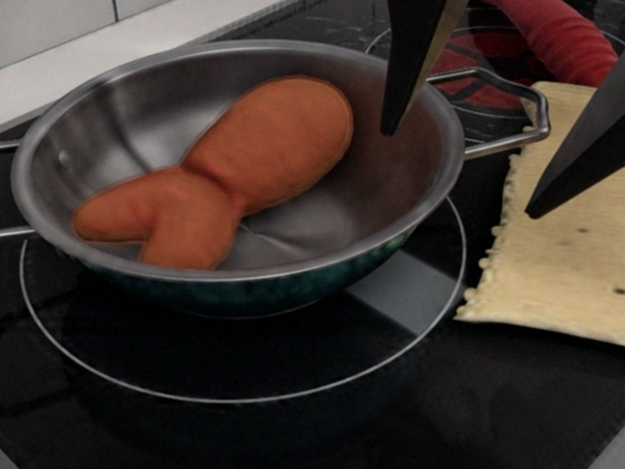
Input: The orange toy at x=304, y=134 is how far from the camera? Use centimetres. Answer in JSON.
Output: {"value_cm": 20.1}
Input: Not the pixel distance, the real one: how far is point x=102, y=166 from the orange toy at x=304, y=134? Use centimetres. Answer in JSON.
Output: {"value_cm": 5.3}
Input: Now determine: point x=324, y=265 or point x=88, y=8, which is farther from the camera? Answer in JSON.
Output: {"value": "point x=88, y=8"}
